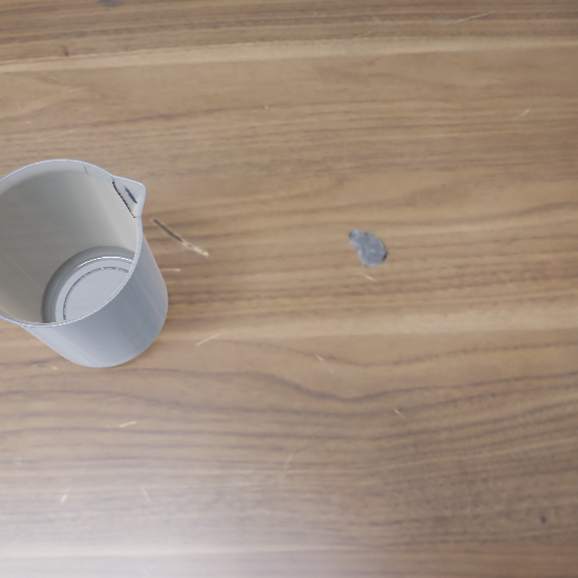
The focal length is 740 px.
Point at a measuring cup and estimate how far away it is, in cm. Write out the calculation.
Location: (22, 257)
Endpoints: (40, 160), (81, 365)
Size in pixels = sqrt((81 - 40)^2 + (365 - 160)^2) = 209 px
True size: about 10.2 cm
Depth = focal length * true size / size in pixels = 740 * 10.2 / 209 = 36.1 cm
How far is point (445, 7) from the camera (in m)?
0.46
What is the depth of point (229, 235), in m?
0.41
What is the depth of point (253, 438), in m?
0.38
